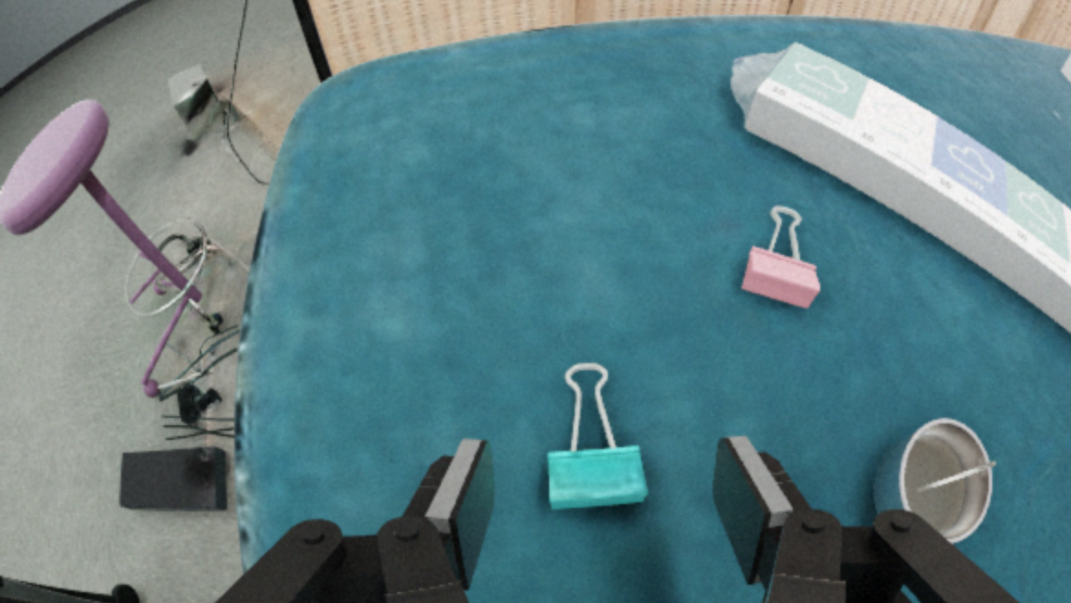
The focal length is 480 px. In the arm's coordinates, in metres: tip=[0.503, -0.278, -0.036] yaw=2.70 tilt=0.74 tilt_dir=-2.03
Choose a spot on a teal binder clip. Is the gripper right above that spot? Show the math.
Teal binder clip: at (603, 475)
Going straight down, the gripper lands at: (599, 486)
Error right in the picture ≈ 0.001 m
Error up in the picture ≈ 0.005 m
Picture right, in the arm's axes = (cos(yaw), sin(yaw)) = (cos(2.70), sin(2.70)) = (-0.904, 0.427)
Picture up, in the arm's axes = (-sin(yaw), cos(yaw)) = (-0.427, -0.904)
Move = error right · picture right + error up · picture up = 0.001 · (-0.904, 0.427) + 0.005 · (-0.427, -0.904) = (-0.003, -0.004) m
Goal = tip + move = (0.503, -0.278) + (-0.003, -0.004) = (0.500, -0.282) m
Distance to move = √((-0.003)² + (-0.004)²) = 0.005 m
Lined up (within 0.02 m)? 0.005 < 0.02, so yes
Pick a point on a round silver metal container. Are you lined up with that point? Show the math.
Round silver metal container: at (941, 464)
Going straight down, the gripper lands at: (599, 486)
Error right in the picture ≈ 0.144 m
Error up in the picture ≈ -0.007 m (measured parallel to the ground, though from here the point appears above the landing spot)
Picture right, in the arm's axes = (cos(yaw), sin(yaw)) = (cos(2.70), sin(2.70)) = (-0.904, 0.427)
Picture up, in the arm's axes = (-sin(yaw), cos(yaw)) = (-0.427, -0.904)
Move = error right · picture right + error up · picture up = 0.144 · (-0.904, 0.427) + (-0.007) · (-0.427, -0.904) = (-0.127, 0.068) m
Goal = tip + move = (0.503, -0.278) + (-0.127, 0.068) = (0.376, -0.210) m
Distance to move = √((-0.127)² + 0.068²) = 0.144 m
Lined up (within 0.02 m)? 0.144 ≥ 0.02, so no
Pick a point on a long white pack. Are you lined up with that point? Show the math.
Long white pack: at (1040, 252)
Going straight down, the gripper lands at: (599, 486)
Error right in the picture ≈ 0.251 m
Error up in the picture ≈ 0.085 m
Picture right, in the arm's axes = (cos(yaw), sin(yaw)) = (cos(2.70), sin(2.70)) = (-0.904, 0.427)
Picture up, in the arm's axes = (-sin(yaw), cos(yaw)) = (-0.427, -0.904)
Move = error right · picture right + error up · picture up = 0.251 · (-0.904, 0.427) + 0.085 · (-0.427, -0.904) = (-0.263, 0.030) m
Goal = tip + move = (0.503, -0.278) + (-0.263, 0.030) = (0.240, -0.248) m
Distance to move = √((-0.263)² + 0.030²) = 0.265 m
Lined up (within 0.02 m)? 0.265 ≥ 0.02, so no
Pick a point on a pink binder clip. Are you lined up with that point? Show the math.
Pink binder clip: at (775, 274)
Going straight down, the gripper lands at: (599, 486)
Error right in the picture ≈ 0.076 m
Error up in the picture ≈ 0.083 m
Picture right, in the arm's axes = (cos(yaw), sin(yaw)) = (cos(2.70), sin(2.70)) = (-0.904, 0.427)
Picture up, in the arm's axes = (-sin(yaw), cos(yaw)) = (-0.427, -0.904)
Move = error right · picture right + error up · picture up = 0.076 · (-0.904, 0.427) + 0.083 · (-0.427, -0.904) = (-0.104, -0.043) m
Goal = tip + move = (0.503, -0.278) + (-0.104, -0.043) = (0.399, -0.321) m
Distance to move = √((-0.104)² + (-0.043)²) = 0.113 m
Lined up (within 0.02 m)? 0.113 ≥ 0.02, so no
